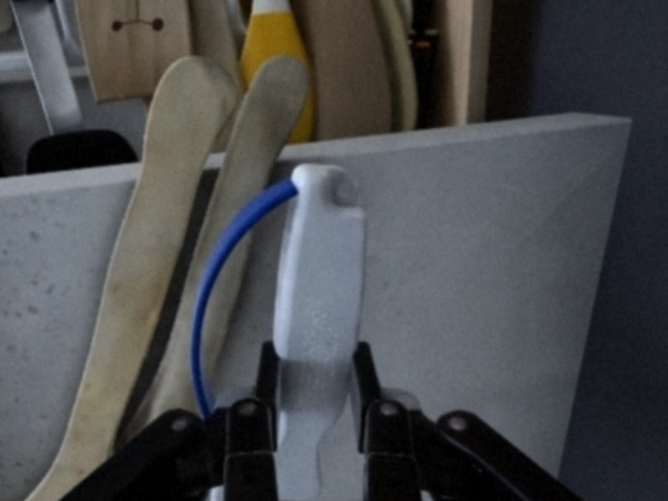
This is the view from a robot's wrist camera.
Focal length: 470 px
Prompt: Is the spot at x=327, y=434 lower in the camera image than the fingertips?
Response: yes

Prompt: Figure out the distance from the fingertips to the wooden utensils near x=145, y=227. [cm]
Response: 8.6

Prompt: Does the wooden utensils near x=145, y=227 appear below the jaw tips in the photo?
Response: no

